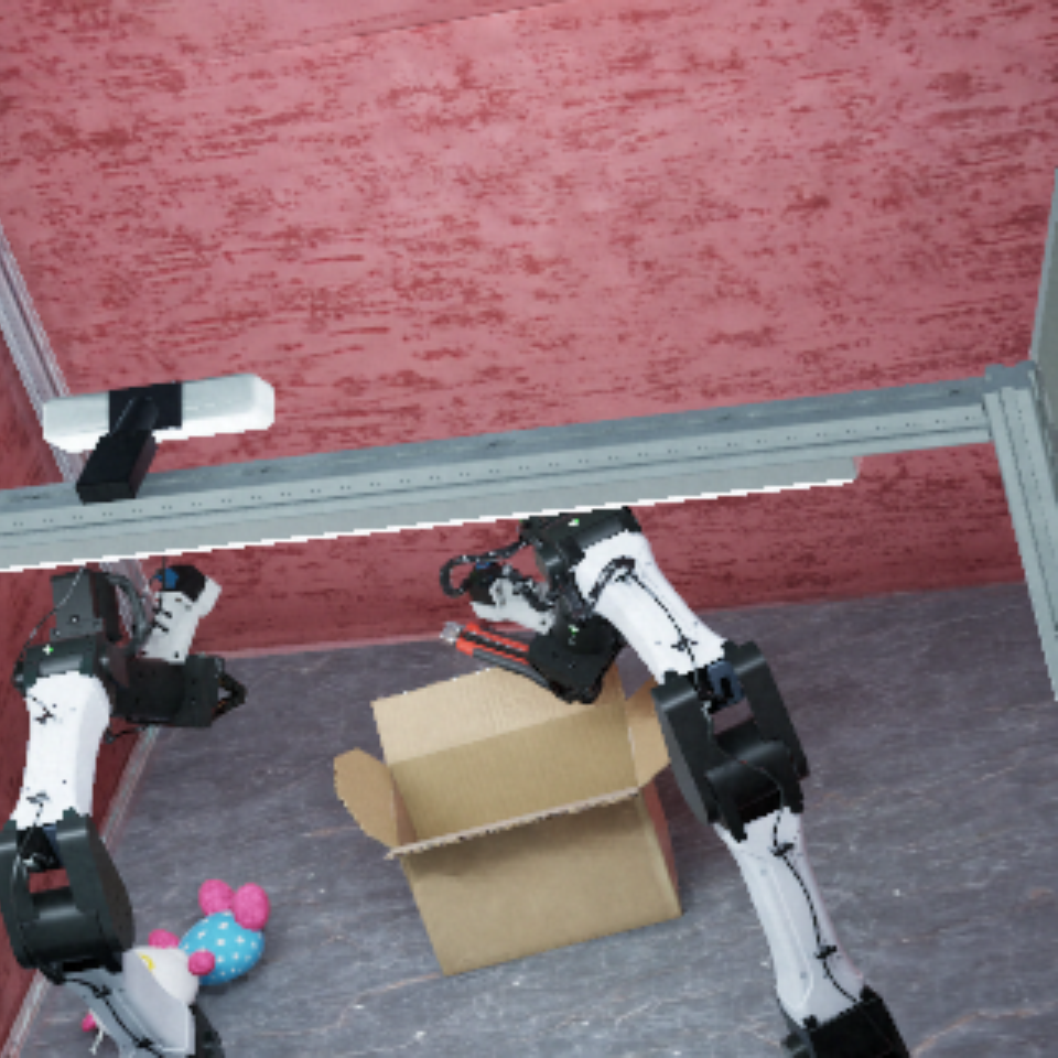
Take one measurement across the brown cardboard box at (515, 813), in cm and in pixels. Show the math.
Actual span ≈ 26.6 cm
Opposite edges: (479, 671), (549, 948)
Span in the image = √((549 - 479)² + (948 - 671)²) = 286 px
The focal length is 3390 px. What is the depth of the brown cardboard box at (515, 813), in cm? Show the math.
Depth = focal length × actual span / span in the image = 3390 × 26.6 / 286 = 315.3 cm
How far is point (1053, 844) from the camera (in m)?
3.05
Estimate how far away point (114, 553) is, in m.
2.31
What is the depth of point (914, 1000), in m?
2.95
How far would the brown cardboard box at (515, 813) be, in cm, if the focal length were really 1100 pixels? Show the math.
Depth = focal length × actual span / span in the image = 1100 × 26.6 / 286 = 102.3 cm
